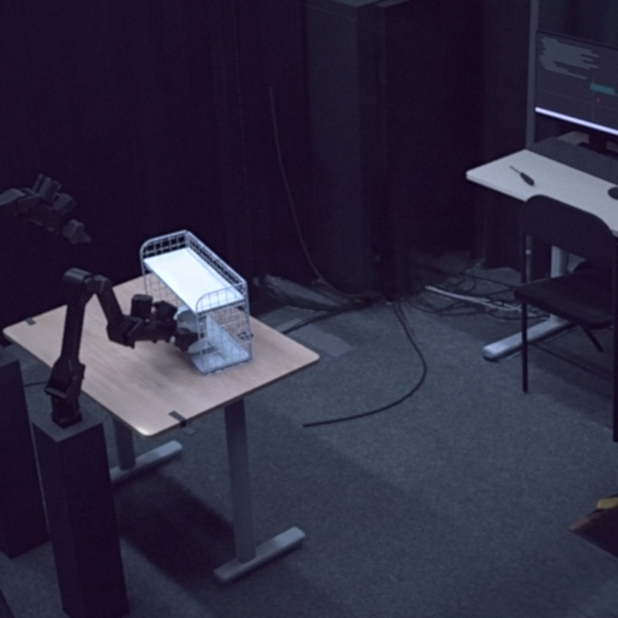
1. In this picture, how far from the camera is the spot at pixel 208,233?
5.71 m
2. Could you estimate how far the wire rack at 187,265 is from the camera?
3.93 m
3. How much more depth does the spot at pixel 6,300 have than the spot at pixel 216,306?
1.56 m
4. Who is nearer to the camera, the spot at pixel 109,121 or the spot at pixel 479,494?
The spot at pixel 479,494
5. Give me the range from the camera to the spot at pixel 228,3.
5.04 m
6. Camera distance of the spot at pixel 394,175?
5.26 m
